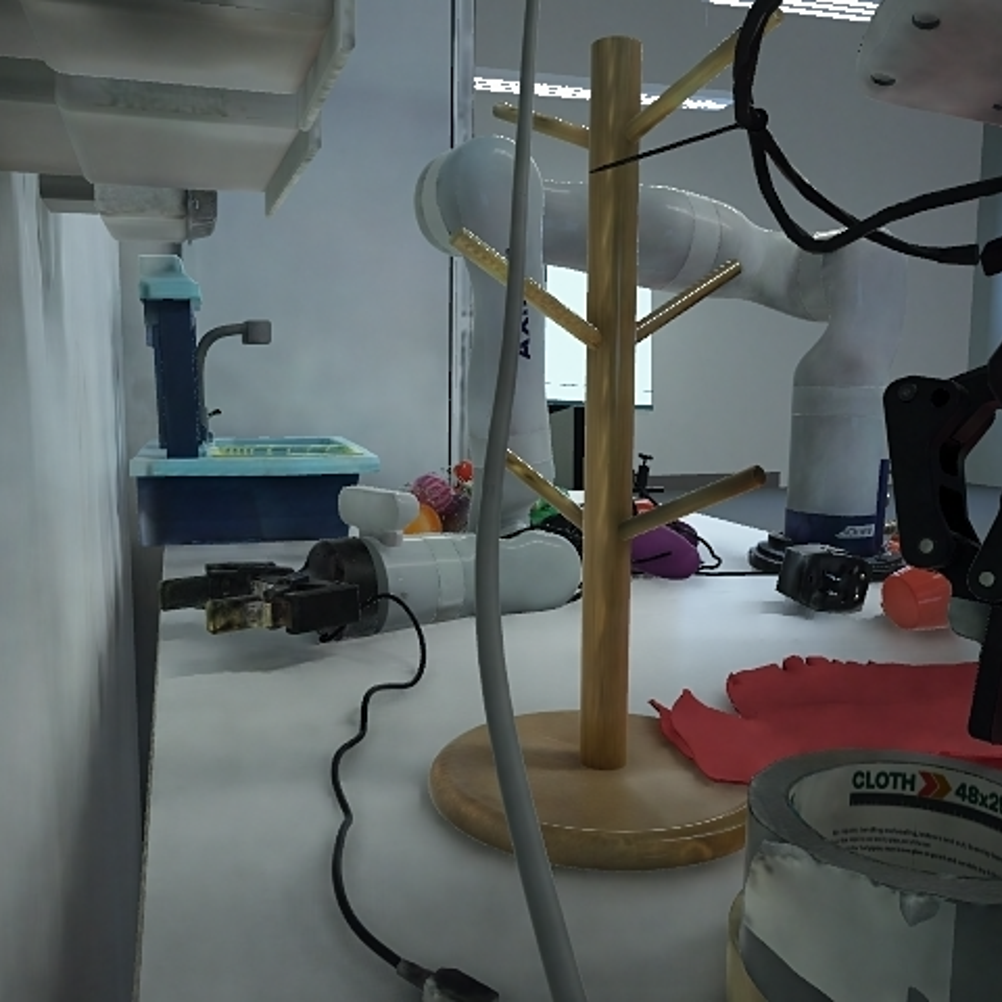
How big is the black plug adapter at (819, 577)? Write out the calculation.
Physical size ≈ 7.4 cm
Edge pixels: (780, 567), (867, 590)
Size in the image = sqrt((867 - 780)^2 + (590 - 567)^2) = 90 px
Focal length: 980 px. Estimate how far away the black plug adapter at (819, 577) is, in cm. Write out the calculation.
Distance = focal length * physical size / size in the image = 980 * 7.4 / 90 = 80.6 cm
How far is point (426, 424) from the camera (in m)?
1.727
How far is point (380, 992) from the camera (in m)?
0.320
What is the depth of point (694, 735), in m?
0.494
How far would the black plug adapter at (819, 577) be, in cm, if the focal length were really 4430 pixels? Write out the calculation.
Distance = focal length * physical size / size in the image = 4430 * 7.4 / 90 = 364.2 cm
